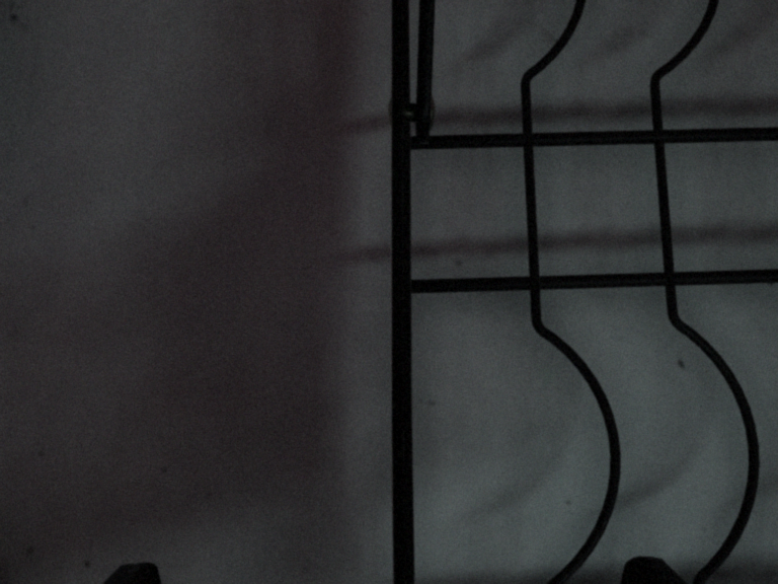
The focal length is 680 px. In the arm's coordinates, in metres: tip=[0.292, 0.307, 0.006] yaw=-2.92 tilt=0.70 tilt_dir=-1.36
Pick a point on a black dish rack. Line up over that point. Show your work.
Black dish rack: pixel (402, 520)
Going straight down, the gripper lands at: (387, 505)
Offset right in the image ≈ 0.002 m
Offset up in the image ≈ 0.009 m, after correcting for the viewing angle (in raw pixels, the point is below the landing spot)
Image right, in the arm's axes = (cos(yaw), sin(yaw)) = (cos(-2.92), sin(-2.92)) = (-0.976, -0.220)
Image up, in the arm's axes = (-sin(yaw), cos(yaw)) = (0.220, -0.976)
Move = offset right × image right + offset up × image up = 0.002 × (-0.976, -0.220) + 0.009 × (0.220, -0.976) = (0.000, -0.009) m
Target = tip + move = (0.292, 0.307) + (0.000, -0.009) = (0.292, 0.298) m
Length of the move = √(0.000² + (-0.009)²) = 0.009 m
Lined up before moving (within 0.02 m)? 0.009 < 0.02, so yes
